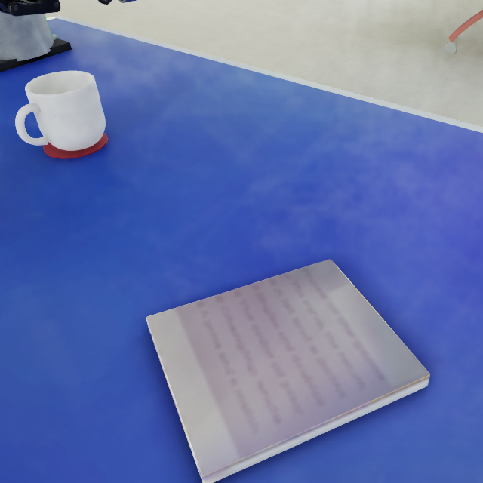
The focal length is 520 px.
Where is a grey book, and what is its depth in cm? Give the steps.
Location: (221, 358)
Edge pixels: (174, 401), (388, 325)
Span in the image = sqrt((388 - 174)^2 + (401 - 325)^2) = 227 px
True span ≈ 19.1 cm
Distance = focal length * true span / span in the image = 520 * 19.1 / 227 = 43.8 cm
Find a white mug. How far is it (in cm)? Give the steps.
Location: (63, 115)
Edge pixels: (60, 71), (60, 149)
Span in the image = 149 - 71 = 78 px
True span ≈ 11.4 cm
Distance = focal length * true span / span in the image = 520 * 11.4 / 78 = 76.0 cm
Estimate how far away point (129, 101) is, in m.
0.893
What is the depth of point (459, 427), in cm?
40.1
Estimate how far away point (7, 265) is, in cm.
55.9
